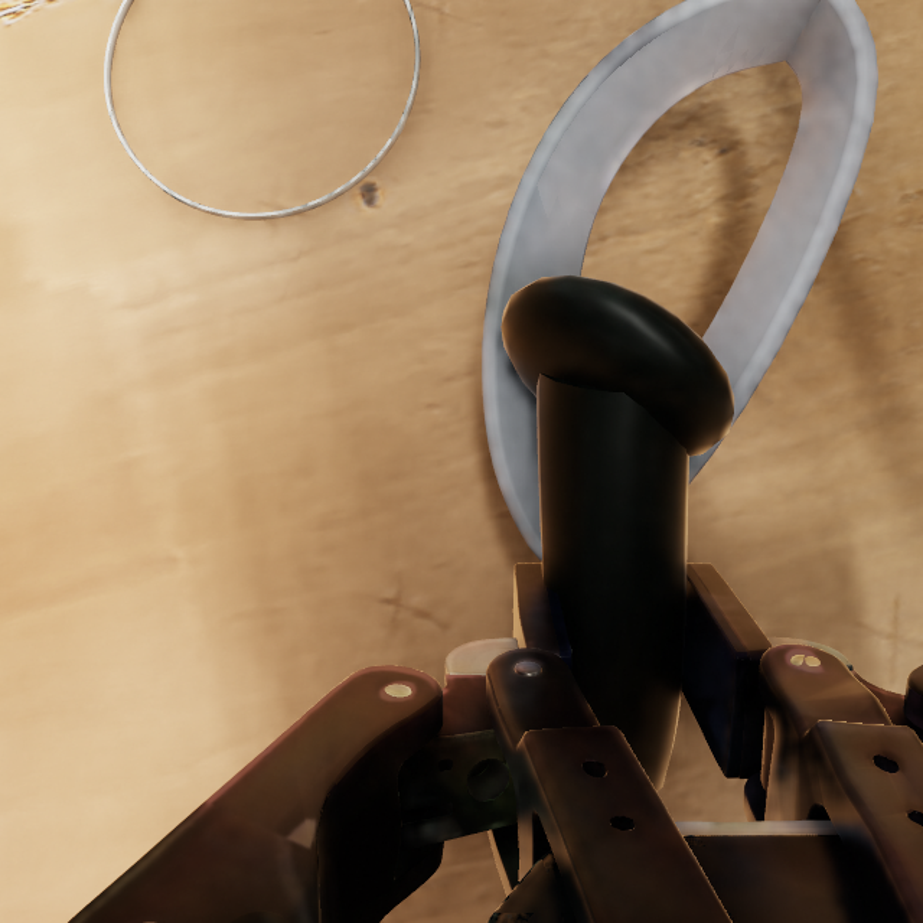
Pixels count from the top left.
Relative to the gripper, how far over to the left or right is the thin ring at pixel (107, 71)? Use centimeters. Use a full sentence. The left/right displacement of the thin ring at pixel (107, 71) relative to the tool tip is 11.3 centimeters to the left.
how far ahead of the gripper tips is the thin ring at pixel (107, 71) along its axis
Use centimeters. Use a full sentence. The fingertips would come level with the thin ring at pixel (107, 71) after a forward move of 9.0 centimeters.
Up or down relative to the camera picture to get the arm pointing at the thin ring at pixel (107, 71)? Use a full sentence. To point straight at the thin ring at pixel (107, 71), the robot's hand shifts in its camera picture up.
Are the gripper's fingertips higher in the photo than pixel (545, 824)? Yes.
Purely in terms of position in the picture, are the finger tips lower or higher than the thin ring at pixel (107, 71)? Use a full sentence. The finger tips are lower in the picture.
